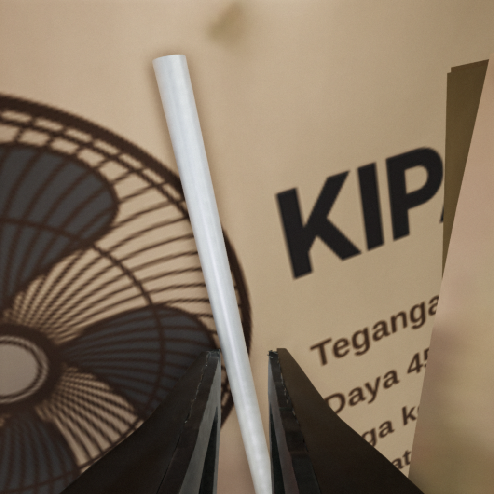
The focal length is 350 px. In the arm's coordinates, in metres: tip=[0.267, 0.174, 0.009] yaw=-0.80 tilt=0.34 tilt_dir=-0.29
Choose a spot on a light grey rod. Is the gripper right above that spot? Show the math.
Light grey rod: pixel (180, 112)
Where the gripper would land: (240, 360)
Error right in the picture ≈ -0.014 m
Error up in the picture ≈ 0.066 m
Picture right, in the arm's axes = (cos(yaw), sin(yaw)) = (cos(-0.80), sin(-0.80)) = (0.697, -0.717)
Picture up, in the arm's axes = (-sin(yaw), cos(yaw)) = (0.717, 0.697)
Move = error right * picture right + error up * picture up = -0.014 * (0.697, -0.717) + 0.066 * (0.717, 0.697) = (0.038, 0.056) m
Goal = tip + move = (0.267, 0.174) + (0.038, 0.056) = (0.305, 0.230) m
Length of the move = sqrt(0.038^2 + 0.056^2) = 0.068 m
Lined up (within 0.02 m)? 0.068 >= 0.02, so no
